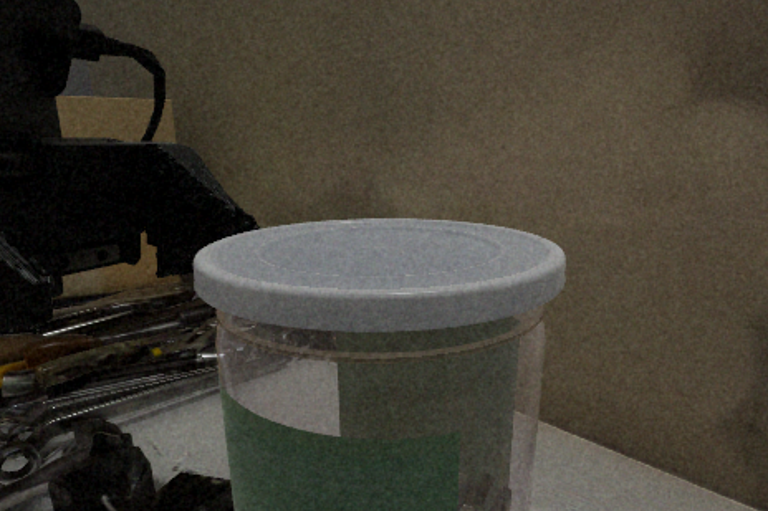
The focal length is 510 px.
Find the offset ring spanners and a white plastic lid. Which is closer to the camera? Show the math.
Offset ring spanners: pixel (121, 409), depth ≈ 39.6 cm
White plastic lid: pixel (462, 262), depth ≈ 11.4 cm
Compare the depths: 11.4 < 39.6
Closer: white plastic lid
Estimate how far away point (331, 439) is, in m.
0.10
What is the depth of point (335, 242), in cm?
13.7
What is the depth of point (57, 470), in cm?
32.4
